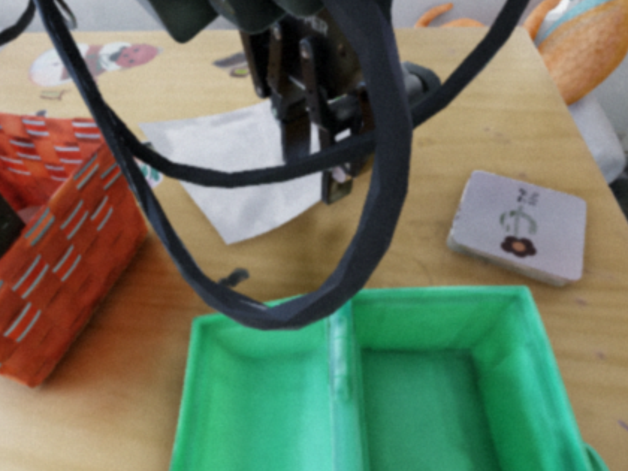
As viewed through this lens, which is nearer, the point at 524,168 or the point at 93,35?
the point at 524,168

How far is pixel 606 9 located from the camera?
0.93 m

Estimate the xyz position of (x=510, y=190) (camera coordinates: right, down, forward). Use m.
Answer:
(0.130, -0.030, 0.265)

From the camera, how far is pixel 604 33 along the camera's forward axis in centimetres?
92.9

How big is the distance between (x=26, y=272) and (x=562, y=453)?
0.746 ft

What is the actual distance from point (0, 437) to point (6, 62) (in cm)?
43.5

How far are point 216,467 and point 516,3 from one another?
19.9 cm

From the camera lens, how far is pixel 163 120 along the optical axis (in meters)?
0.34

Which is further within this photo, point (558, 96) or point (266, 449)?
point (558, 96)

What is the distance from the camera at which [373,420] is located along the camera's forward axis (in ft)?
0.60

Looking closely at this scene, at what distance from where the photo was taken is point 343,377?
140 millimetres

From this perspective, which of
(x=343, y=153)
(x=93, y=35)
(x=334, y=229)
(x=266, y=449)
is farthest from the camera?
(x=93, y=35)

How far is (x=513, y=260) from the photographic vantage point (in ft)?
0.76

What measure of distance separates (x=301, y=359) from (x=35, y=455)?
144mm

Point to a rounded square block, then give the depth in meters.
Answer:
(495, 232), 0.243 meters

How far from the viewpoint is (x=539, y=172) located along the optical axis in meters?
0.30

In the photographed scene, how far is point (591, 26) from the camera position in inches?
36.77

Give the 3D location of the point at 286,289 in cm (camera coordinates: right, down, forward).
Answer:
(-1.9, 3.4, 23.2)
